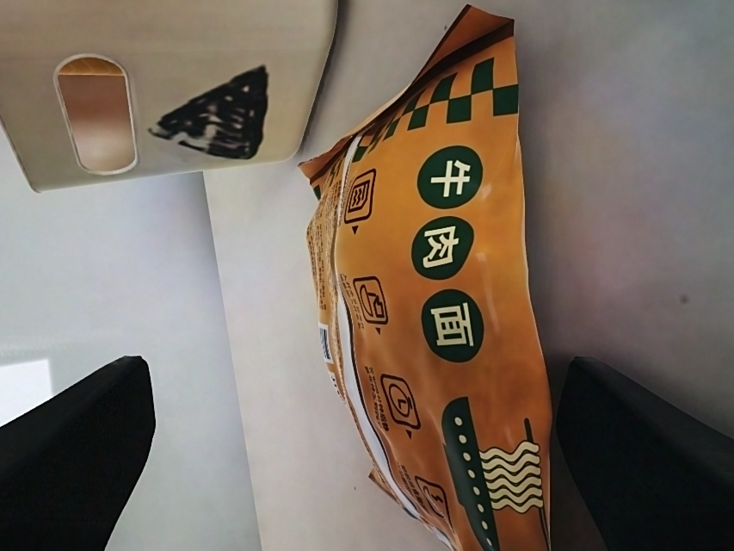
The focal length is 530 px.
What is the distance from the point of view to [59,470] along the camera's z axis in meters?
0.086

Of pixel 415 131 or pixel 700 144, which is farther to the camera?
pixel 415 131

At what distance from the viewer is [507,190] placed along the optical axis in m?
0.126

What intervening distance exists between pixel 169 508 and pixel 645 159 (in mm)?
773

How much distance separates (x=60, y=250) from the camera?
0.735 m

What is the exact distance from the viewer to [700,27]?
9.3cm

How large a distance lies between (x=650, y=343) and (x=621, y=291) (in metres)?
0.012

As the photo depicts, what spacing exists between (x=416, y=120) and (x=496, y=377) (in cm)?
6.6

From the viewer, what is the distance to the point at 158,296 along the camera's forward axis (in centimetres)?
77.0

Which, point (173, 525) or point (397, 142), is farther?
point (173, 525)

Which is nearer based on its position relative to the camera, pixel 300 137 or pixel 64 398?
pixel 64 398

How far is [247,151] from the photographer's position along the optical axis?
29.8 centimetres

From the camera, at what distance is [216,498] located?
0.746 metres

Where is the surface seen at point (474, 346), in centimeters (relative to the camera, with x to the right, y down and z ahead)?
(2.4, 1.6, 11.9)

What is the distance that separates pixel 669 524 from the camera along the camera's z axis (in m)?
0.082

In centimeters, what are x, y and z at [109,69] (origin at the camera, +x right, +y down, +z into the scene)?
(-12.8, -10.2, 26.5)

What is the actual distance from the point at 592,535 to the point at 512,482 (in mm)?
37

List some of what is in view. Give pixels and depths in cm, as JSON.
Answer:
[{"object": "orange snack bag", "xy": [453, 389], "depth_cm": 12.4}]
